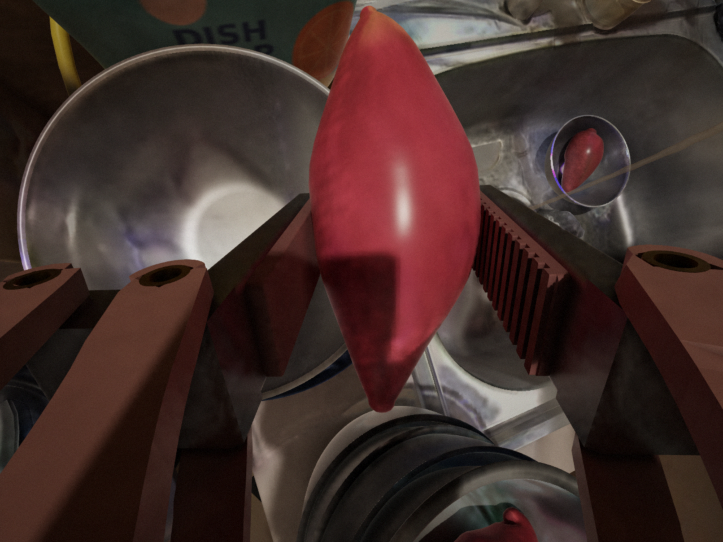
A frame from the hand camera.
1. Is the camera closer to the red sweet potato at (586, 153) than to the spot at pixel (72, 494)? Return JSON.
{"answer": false}
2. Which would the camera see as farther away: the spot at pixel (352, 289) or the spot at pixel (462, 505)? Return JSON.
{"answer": "spot at pixel (462, 505)"}
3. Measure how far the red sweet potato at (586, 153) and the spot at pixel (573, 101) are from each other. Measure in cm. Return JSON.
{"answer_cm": 8.1}
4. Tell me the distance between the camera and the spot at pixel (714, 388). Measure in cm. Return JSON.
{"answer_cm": 2.3}
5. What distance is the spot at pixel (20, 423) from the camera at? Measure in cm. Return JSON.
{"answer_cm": 53.4}
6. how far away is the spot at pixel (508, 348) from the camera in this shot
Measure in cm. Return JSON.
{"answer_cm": 43.8}
